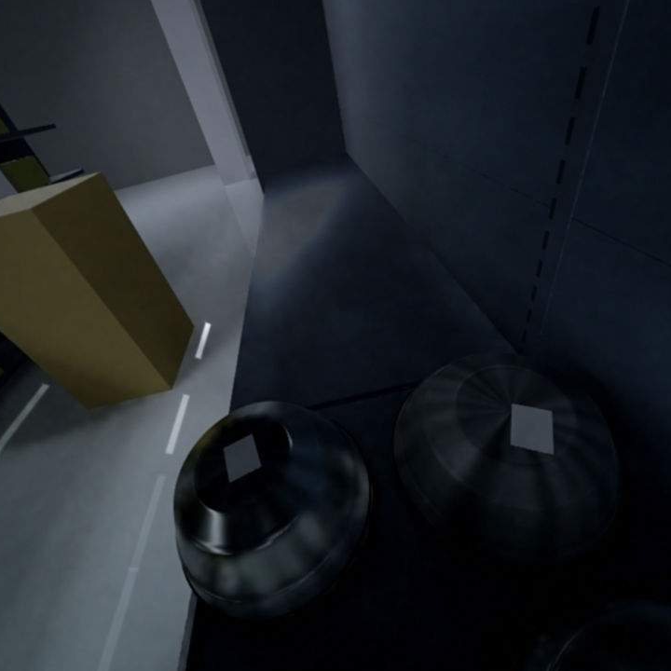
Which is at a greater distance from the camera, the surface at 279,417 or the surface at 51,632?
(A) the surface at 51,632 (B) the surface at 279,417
(A)
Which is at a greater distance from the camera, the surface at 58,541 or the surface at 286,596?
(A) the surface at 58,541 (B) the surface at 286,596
(A)
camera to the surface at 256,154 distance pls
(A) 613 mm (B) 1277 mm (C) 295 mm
(B)
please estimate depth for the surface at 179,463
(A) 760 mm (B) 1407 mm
(B)
